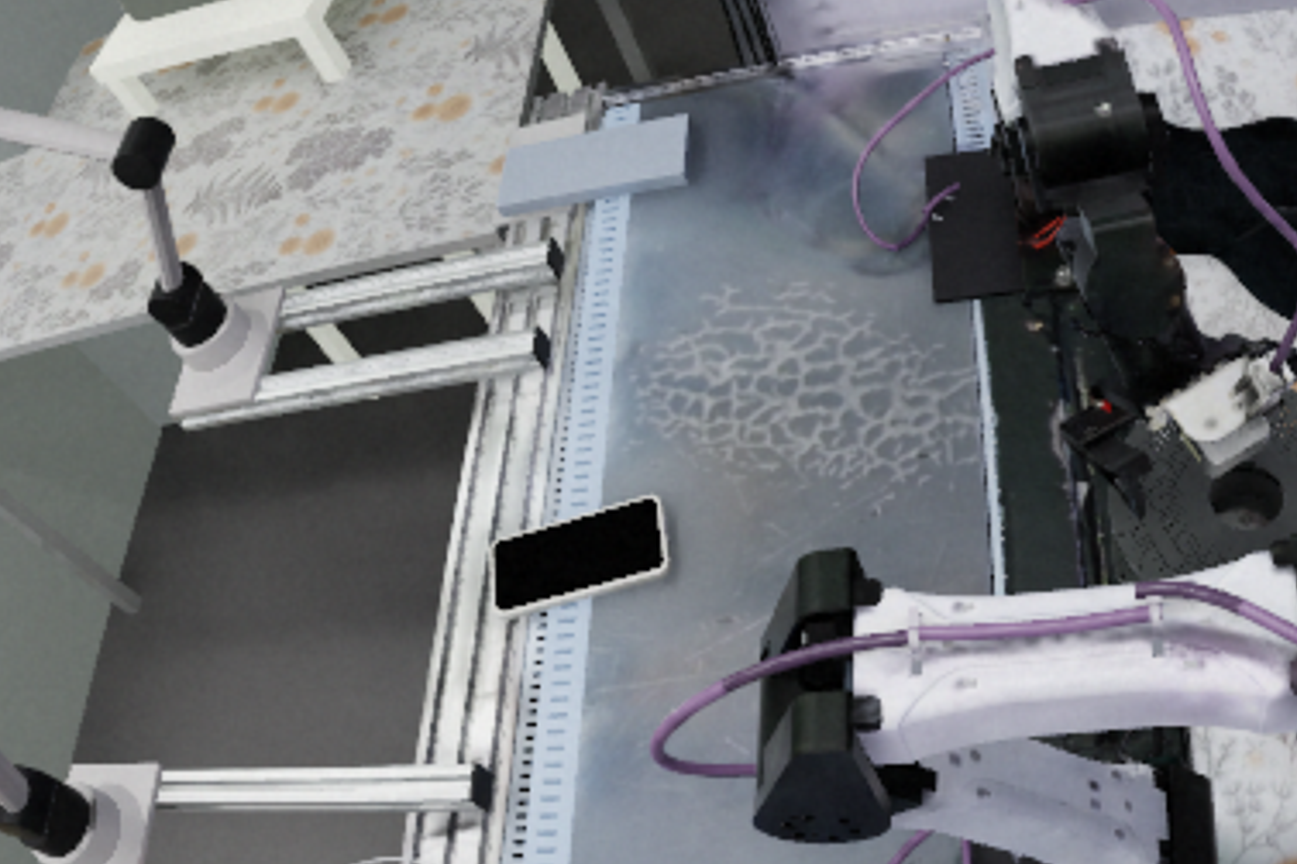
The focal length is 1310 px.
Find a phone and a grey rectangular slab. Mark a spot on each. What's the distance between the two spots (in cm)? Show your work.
Phone: at (593, 555), depth ≈ 108.4 cm
Grey rectangular slab: at (586, 177), depth ≈ 131.9 cm
Difference in the image plane ≈ 38.2 cm
Depth difference = 131.9 - 108.4 = 23.5 cm
Total distance = √(difference in the image plane² + depth difference²) = √(38.2² + 23.5²) = 44.8 cm
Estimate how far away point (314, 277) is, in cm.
146.0
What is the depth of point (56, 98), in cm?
193.3
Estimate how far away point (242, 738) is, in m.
2.07
